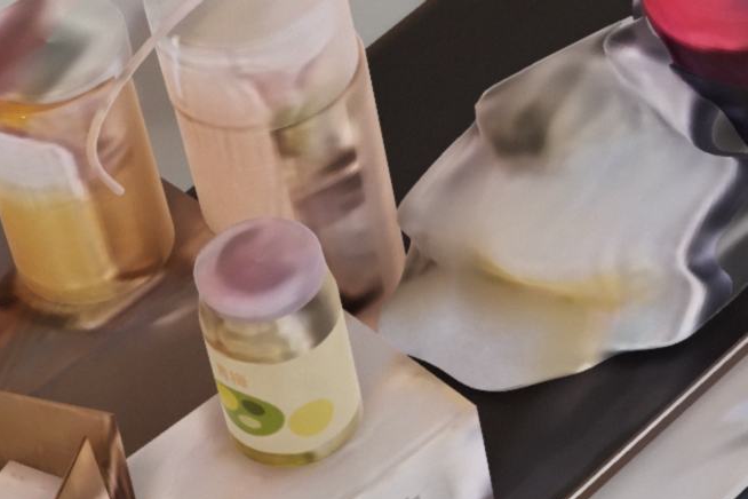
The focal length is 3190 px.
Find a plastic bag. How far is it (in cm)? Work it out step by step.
Pixel: (575, 210)
Endpoints: (377, 325), (737, 132)
Span in the image = √((737 − 377)² + (325 − 132)²) = 408 px
Physical span ≈ 22.3 cm
Distance from the camera = focal length × physical span ÷ span in the image = 3190 × 22.3 ÷ 408 = 174.4 cm
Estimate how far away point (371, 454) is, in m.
1.633
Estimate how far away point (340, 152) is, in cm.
168.0
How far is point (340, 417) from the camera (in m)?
1.621
